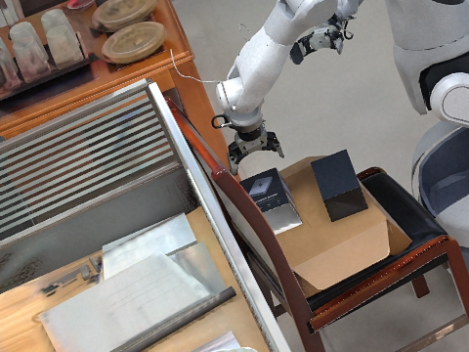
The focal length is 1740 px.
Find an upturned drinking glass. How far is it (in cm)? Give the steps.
Position in the image: (63, 47)
Endpoints: (55, 27), (71, 64)
Size in the image = √((71 − 55)² + (64 − 27)²) = 40 px
Physical size ≈ 12.2 cm
Distance from the camera = focal length × physical size ÷ size in the image = 1740 × 12.2 ÷ 40 = 530.7 cm
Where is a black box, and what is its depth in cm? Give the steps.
Position in the image: (340, 198)
Endpoints: (320, 192), (357, 178)
Size in the image = √((357 − 320)² + (192 − 178)²) = 40 px
Physical size ≈ 9.5 cm
Distance from the camera = focal length × physical size ÷ size in the image = 1740 × 9.5 ÷ 40 = 413.2 cm
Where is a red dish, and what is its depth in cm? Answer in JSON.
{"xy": [79, 5], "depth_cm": 566.7}
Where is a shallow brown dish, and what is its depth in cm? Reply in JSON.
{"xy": [134, 10], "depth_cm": 549.0}
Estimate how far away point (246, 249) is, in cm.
445.4
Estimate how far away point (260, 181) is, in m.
4.316
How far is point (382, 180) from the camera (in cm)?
446.8
